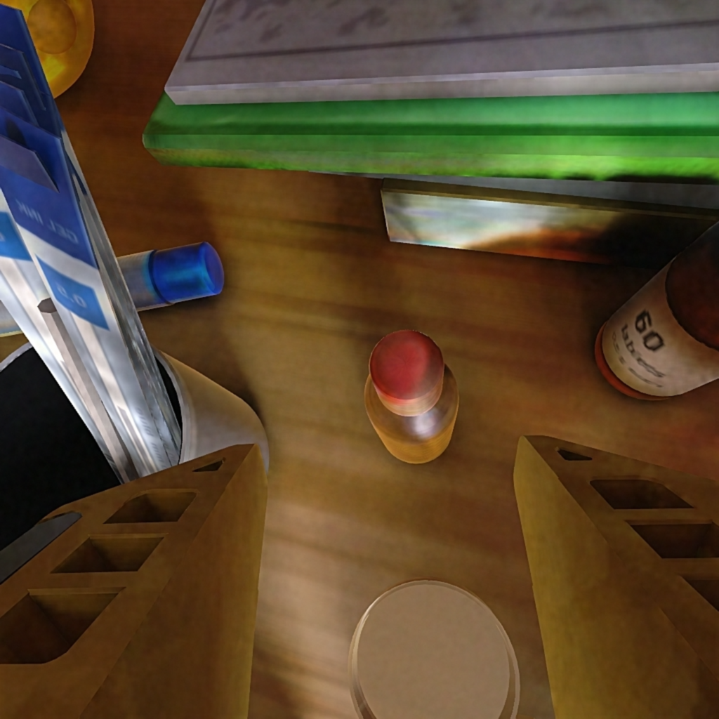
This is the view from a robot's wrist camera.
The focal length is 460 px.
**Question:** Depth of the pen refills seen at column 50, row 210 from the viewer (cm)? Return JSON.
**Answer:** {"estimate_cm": 7.8}

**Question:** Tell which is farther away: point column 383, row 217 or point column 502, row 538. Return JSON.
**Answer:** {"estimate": "point column 383, row 217"}

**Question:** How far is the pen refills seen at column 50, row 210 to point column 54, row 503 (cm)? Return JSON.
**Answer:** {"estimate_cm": 13.7}

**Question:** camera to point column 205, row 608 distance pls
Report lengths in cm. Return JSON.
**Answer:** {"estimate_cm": 6.3}

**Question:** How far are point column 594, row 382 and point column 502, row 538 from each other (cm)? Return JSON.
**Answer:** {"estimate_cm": 7.8}

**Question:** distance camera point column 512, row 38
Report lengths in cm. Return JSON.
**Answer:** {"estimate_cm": 11.5}

